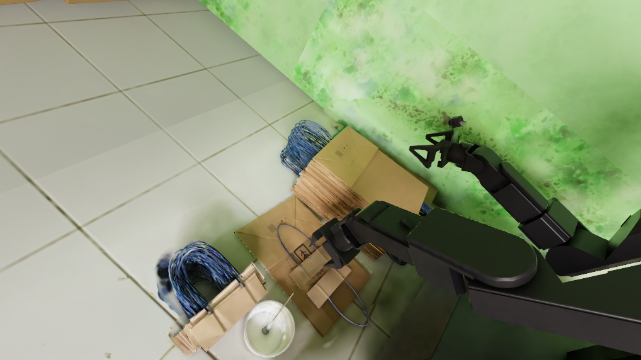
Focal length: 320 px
In this image, the depth of the brown paper bag at (x=252, y=234) is roughly 32 in.
The camera sees the white bowl at (x=271, y=345) at a depth of 26 in.
Comparing the spot at pixel (x=500, y=160) with the cardboard holder at (x=209, y=329), the nearer to the camera is the cardboard holder at (x=209, y=329).
The actual distance between the white bowl at (x=271, y=345) and the cardboard holder at (x=209, y=329) is close to 6 in.
The straight-line distance between the spot at pixel (x=511, y=50) and the cardboard strip at (x=327, y=280) is 33 in.
The nearer to the camera, of the spot at pixel (x=175, y=83) and the spot at pixel (x=330, y=270), is the spot at pixel (x=330, y=270).
The camera is separated from the cardboard strip at (x=327, y=280) by 32 in.
